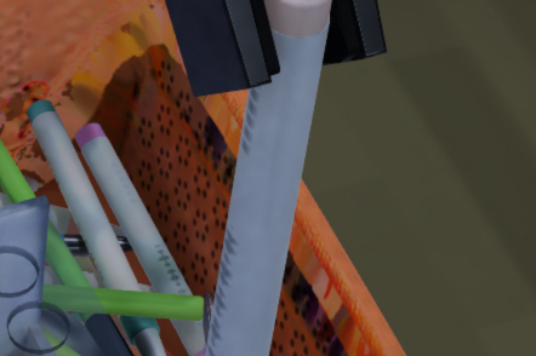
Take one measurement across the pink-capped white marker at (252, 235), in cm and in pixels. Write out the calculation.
Real span ≈ 1.1 cm
Opposite edges: (225, 230), (289, 242)
Span in pixels = √((289 - 225)² + (242 - 230)²) = 65 px
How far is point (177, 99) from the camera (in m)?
0.962
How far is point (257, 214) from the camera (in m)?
0.450
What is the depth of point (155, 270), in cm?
96.0
